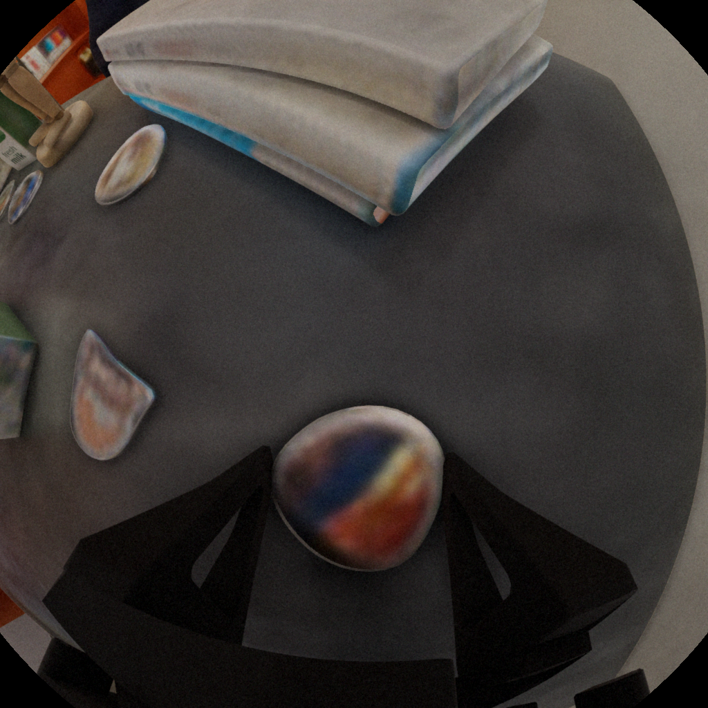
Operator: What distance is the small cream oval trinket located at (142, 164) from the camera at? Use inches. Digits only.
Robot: 5.3
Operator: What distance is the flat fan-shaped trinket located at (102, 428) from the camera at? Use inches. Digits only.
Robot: 4.7
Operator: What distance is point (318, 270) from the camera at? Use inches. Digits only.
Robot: 5.0
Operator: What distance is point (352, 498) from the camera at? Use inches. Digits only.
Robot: 4.2
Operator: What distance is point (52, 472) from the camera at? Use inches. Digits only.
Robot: 4.8
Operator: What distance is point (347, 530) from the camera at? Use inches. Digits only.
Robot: 4.1
